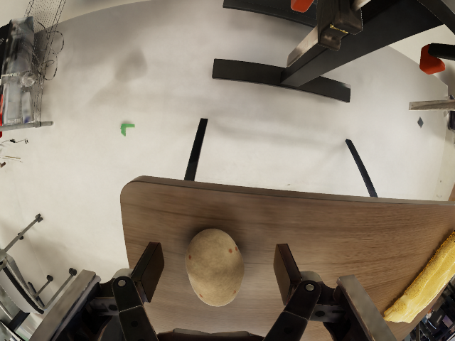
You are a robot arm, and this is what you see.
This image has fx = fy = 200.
- sideways and up-down TCP shift to the point at [171, 216] (centimeters; count right and up as positive): [-3, 2]
- EE-frame vertical error the point at [173, 184] (centimeters; count up as positive): 4
- end effector move to the point at [243, 222] (L/R, U/D, F/B) (centimeters; positive means right and up and forward): [2, 2, 1]
- side shift to align with the point at [173, 184] (centimeters; use signs: + is right): -3
